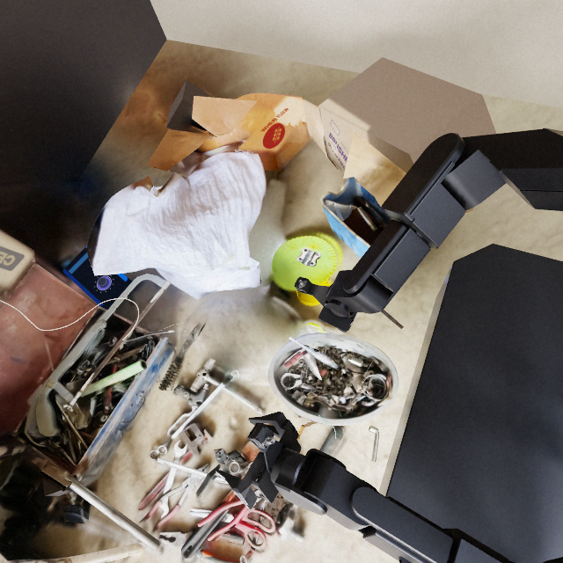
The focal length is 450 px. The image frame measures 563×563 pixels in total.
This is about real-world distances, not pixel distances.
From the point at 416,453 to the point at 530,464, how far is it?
181 mm

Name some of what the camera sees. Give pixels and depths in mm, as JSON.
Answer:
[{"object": "green plastic plate", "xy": [289, 271], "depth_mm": 1203}, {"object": "brown carton", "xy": [204, 122], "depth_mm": 1064}, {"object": "white sack", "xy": [188, 246], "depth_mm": 954}]

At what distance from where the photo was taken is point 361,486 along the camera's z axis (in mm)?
645

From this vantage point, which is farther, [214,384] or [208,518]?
[214,384]

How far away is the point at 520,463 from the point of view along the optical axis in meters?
0.75

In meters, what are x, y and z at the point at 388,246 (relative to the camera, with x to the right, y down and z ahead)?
(0.180, -0.059, 0.757)

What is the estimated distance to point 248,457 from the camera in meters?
1.02

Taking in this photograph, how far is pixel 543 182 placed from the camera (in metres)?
0.58

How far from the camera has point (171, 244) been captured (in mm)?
958

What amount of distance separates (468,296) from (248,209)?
508 mm

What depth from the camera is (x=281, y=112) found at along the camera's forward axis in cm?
118.0

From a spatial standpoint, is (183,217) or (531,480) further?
(183,217)

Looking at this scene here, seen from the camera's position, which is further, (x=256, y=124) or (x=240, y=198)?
(x=256, y=124)

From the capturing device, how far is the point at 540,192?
0.59 meters

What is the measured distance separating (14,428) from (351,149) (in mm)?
1004

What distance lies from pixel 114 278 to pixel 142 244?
0.972ft

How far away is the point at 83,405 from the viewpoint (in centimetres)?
104.4

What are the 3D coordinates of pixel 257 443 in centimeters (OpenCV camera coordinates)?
(-3.6, 23.9, 66.3)
